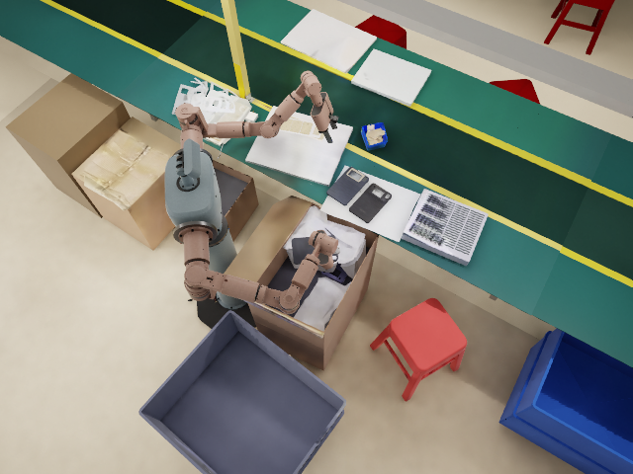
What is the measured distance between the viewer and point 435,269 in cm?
307.9

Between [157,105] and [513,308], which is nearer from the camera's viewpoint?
[157,105]

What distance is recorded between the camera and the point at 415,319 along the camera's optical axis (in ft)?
8.10

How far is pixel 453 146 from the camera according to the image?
103.13 inches

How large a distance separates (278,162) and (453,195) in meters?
0.88

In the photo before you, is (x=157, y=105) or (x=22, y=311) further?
(x=22, y=311)

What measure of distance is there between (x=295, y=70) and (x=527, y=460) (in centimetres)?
242.5

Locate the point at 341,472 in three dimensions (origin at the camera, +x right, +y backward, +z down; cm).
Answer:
(12.7, -255.8, 119.1)

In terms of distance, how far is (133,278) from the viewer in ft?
10.07

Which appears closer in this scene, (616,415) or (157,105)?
(616,415)

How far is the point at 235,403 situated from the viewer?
2.47 metres

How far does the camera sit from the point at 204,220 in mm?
1943

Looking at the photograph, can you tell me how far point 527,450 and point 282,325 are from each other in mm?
1432

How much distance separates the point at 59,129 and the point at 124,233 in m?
0.73

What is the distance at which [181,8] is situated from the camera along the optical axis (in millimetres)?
3144

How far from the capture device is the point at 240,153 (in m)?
2.61

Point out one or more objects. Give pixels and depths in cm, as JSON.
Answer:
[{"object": "navy blue phone case", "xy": [341, 187], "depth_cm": 248.8}, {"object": "red plastic stool", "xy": [426, 334], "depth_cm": 243.2}, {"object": "white rectangular slab", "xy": [377, 66], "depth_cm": 286.0}, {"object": "grey-blue crate", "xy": [216, 401], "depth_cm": 247.6}, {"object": "cardboard box", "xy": [123, 172], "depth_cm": 287.9}, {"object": "white sheet", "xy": [396, 213], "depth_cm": 242.8}]

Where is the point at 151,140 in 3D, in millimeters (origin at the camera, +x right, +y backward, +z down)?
(-967, -2976, -566)
